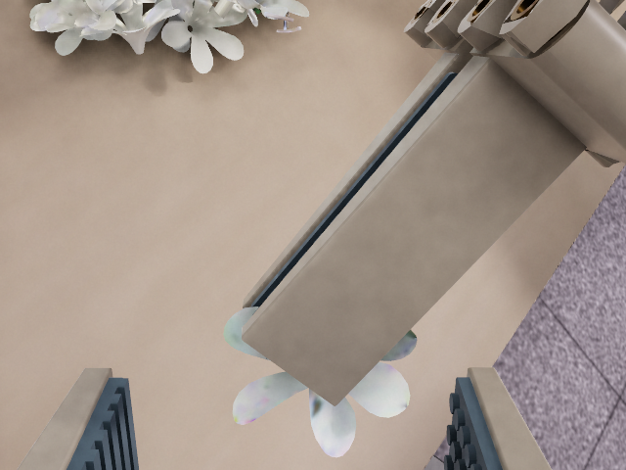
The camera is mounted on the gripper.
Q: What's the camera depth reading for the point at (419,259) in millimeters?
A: 112mm
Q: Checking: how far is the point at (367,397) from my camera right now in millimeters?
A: 134mm
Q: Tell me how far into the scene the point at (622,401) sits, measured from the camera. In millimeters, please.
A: 1441mm
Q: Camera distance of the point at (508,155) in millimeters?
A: 107mm
